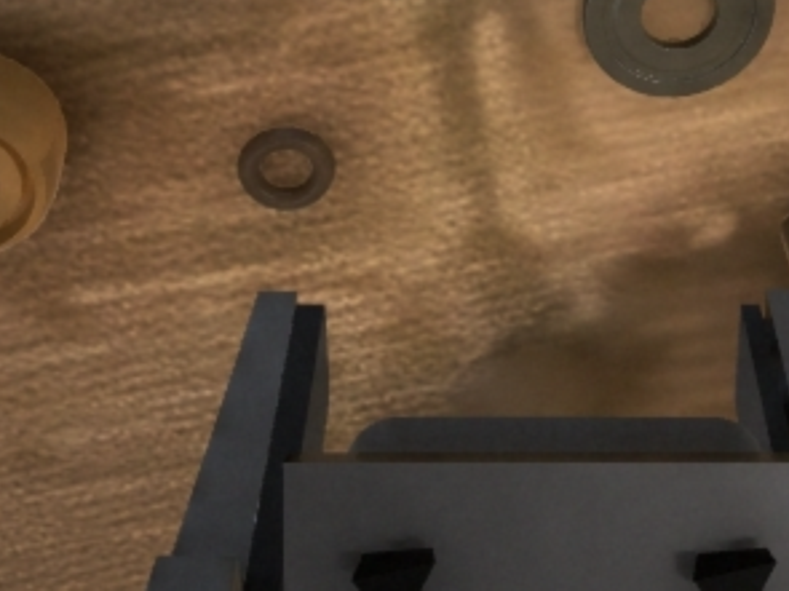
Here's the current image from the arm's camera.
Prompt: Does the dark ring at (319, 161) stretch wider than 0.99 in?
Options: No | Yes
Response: No

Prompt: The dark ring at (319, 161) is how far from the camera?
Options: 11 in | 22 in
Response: 11 in

